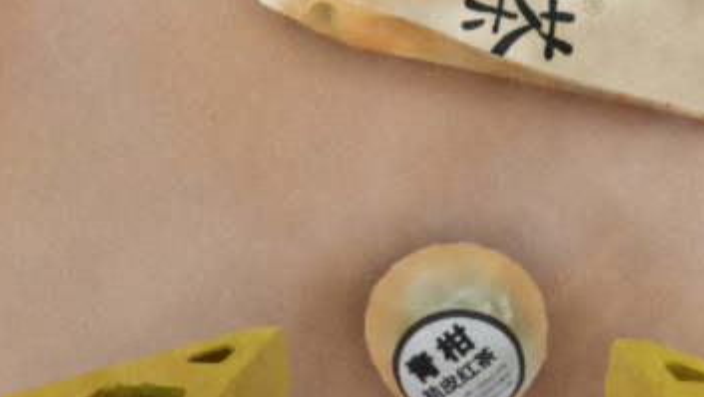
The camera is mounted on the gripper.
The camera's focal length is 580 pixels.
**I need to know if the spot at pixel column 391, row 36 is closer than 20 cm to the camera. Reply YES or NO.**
YES

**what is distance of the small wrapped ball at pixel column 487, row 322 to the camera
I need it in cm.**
10 cm

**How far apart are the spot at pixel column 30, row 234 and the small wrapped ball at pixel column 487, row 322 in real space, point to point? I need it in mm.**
116 mm

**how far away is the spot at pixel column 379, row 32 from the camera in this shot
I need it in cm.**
13 cm

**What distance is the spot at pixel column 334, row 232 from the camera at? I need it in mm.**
143 mm

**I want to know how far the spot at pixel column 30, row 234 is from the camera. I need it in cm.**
16 cm

